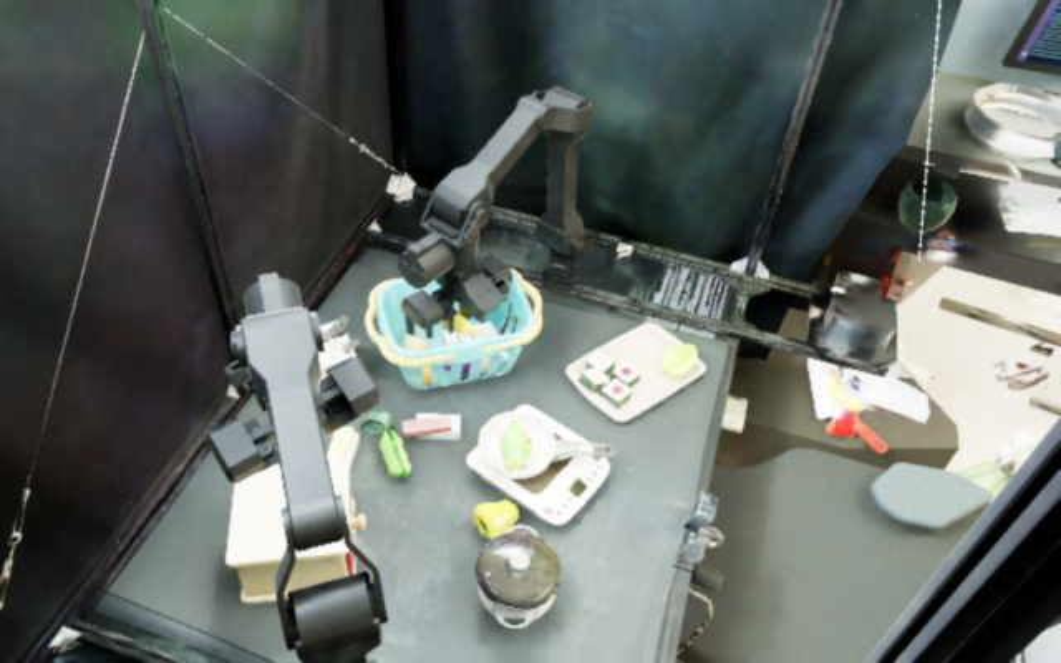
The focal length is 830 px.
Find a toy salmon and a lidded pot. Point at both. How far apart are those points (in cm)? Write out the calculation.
Toy salmon: at (436, 425), depth ≈ 130.2 cm
Lidded pot: at (514, 566), depth ≈ 107.7 cm
Offset in the image plane ≈ 20.2 cm
Depth offset = 130.2 - 107.7 = 22.5 cm
Total distance = √(offset in the image plane² + depth offset²) = √(20.2² + 22.5²) = 30.2 cm
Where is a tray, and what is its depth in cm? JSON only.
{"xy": [652, 343], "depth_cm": 150.1}
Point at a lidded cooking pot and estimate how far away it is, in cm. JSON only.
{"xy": [504, 619], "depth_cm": 106.8}
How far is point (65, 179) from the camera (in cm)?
88.4
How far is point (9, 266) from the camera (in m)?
0.841
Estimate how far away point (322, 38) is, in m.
1.325
